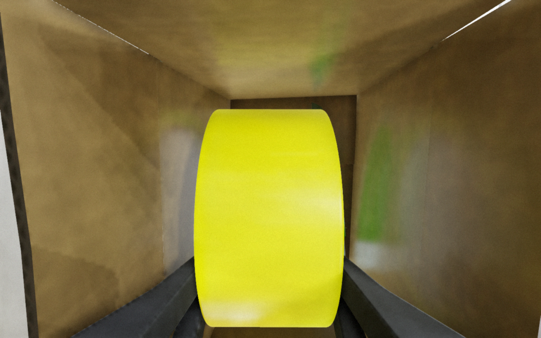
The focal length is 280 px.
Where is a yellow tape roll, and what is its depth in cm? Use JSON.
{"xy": [287, 225], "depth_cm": 8.5}
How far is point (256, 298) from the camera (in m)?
0.090
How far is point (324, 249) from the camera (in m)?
0.085
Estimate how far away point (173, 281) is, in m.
0.079
